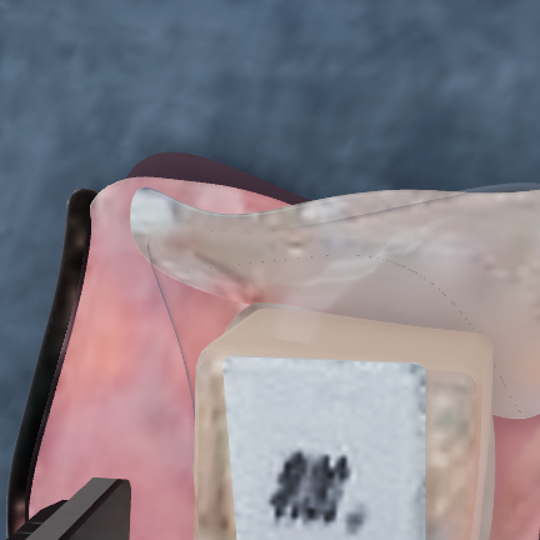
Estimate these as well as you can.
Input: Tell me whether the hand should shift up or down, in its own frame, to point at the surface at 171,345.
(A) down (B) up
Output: (B)
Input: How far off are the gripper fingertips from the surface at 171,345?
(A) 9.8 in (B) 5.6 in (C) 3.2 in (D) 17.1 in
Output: (C)
